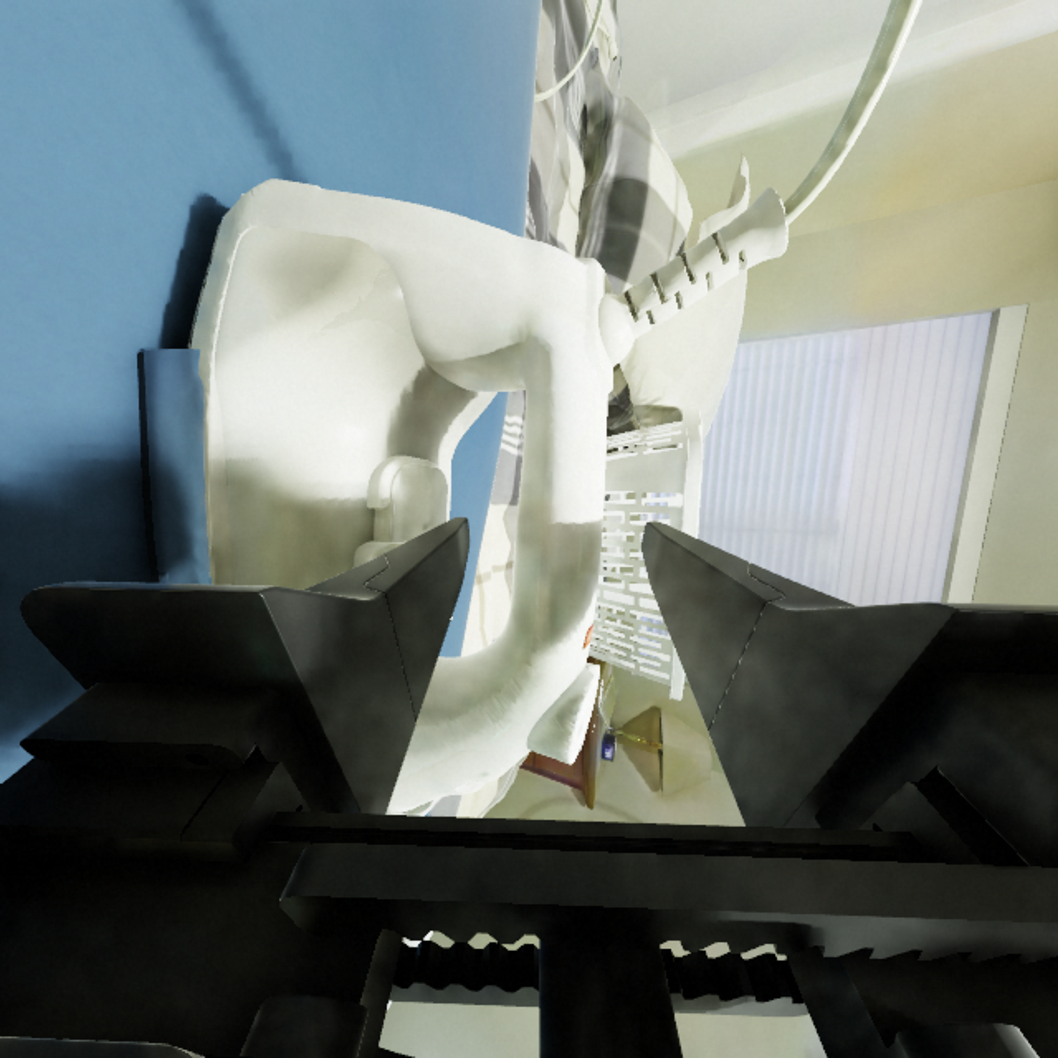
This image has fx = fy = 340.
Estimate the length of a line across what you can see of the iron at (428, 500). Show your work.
Actual size ≈ 13.4 cm
Edge pixels: (142, 487), (603, 509)
Size in pixels = √((603 − 142)² + (509 − 487)²) = 462 px
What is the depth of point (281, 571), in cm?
10.6
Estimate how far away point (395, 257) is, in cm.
8.9
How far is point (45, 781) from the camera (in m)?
0.037
